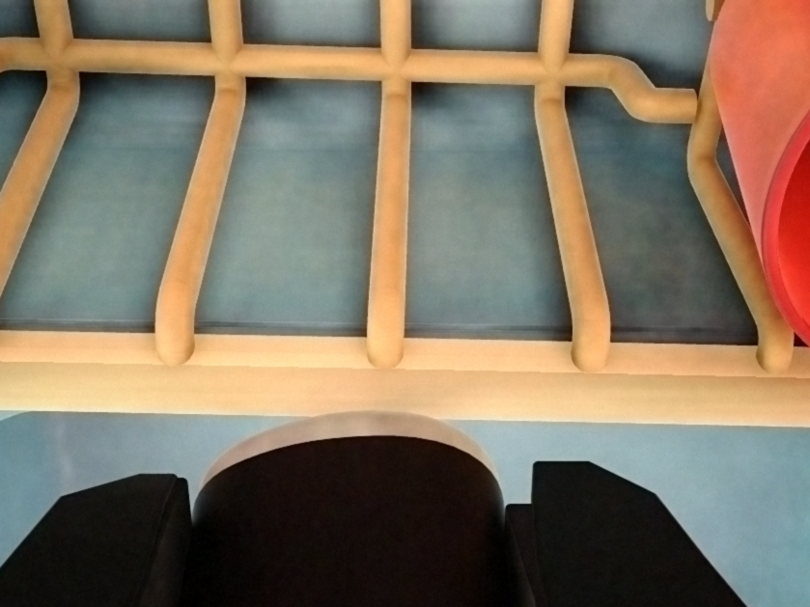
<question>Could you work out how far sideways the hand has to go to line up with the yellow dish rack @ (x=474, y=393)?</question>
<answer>0.5 inches right.</answer>
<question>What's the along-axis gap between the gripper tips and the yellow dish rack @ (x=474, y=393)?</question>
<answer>About 1.3 inches.</answer>
